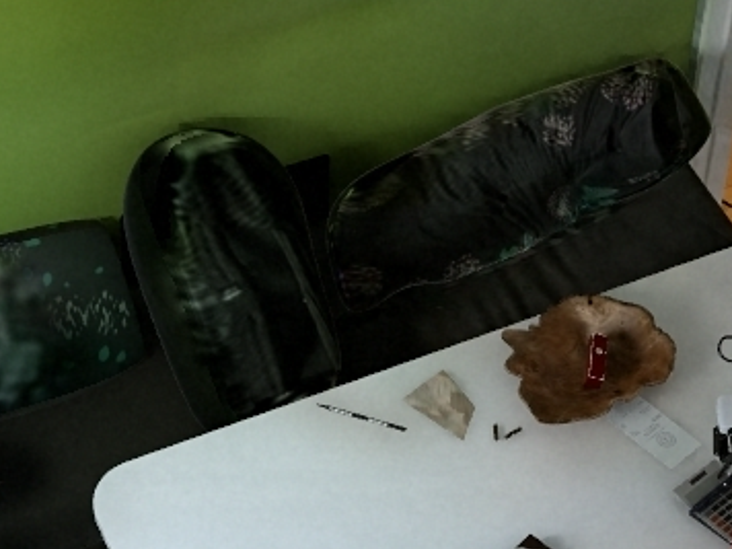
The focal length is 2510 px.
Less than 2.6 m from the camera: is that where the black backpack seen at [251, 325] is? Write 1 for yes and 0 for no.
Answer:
0
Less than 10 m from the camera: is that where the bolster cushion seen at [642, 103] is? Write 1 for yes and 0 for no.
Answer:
1
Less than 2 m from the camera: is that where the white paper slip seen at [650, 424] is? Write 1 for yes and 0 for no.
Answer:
0
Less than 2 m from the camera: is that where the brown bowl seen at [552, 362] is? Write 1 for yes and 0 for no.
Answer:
0
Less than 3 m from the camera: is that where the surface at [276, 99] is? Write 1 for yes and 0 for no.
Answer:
0
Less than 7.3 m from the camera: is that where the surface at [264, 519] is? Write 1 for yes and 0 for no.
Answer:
1
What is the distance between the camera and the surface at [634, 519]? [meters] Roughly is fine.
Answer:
approx. 4.2 m
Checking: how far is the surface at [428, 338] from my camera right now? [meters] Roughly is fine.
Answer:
approx. 4.8 m
